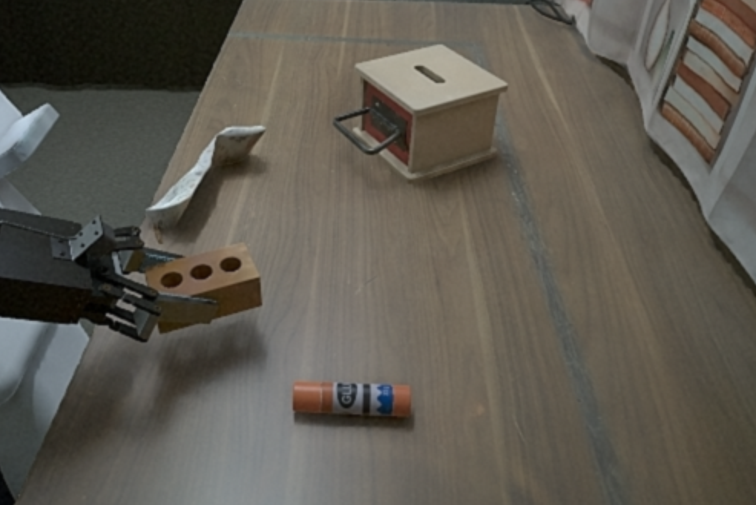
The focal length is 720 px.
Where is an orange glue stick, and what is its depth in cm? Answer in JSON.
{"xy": [364, 399], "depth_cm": 63.2}
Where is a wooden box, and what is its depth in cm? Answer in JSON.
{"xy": [471, 105], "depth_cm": 94.1}
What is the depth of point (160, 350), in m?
0.708
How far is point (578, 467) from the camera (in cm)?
60.4
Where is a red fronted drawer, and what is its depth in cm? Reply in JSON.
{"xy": [393, 132], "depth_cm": 95.4}
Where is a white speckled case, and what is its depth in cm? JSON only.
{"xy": [172, 209], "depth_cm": 83.5}
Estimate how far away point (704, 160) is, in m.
0.880
